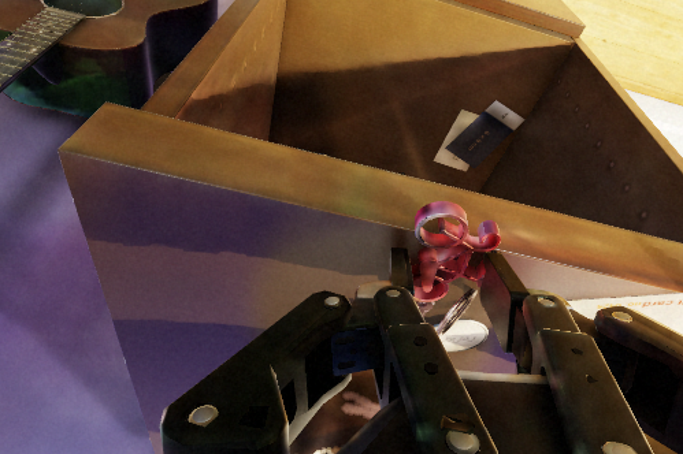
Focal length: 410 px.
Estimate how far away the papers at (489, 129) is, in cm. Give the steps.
Real size ≈ 9.7 cm
Edge pixels: (459, 158), (510, 109)
Size in pixels = √((510 − 459)² + (158 − 109)²) = 71 px
Distance = focal length × real size / size in pixels = 410 × 9.7 / 71 = 56.0 cm
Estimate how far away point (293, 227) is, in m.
0.159
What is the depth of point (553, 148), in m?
0.467
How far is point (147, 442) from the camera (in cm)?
43.7
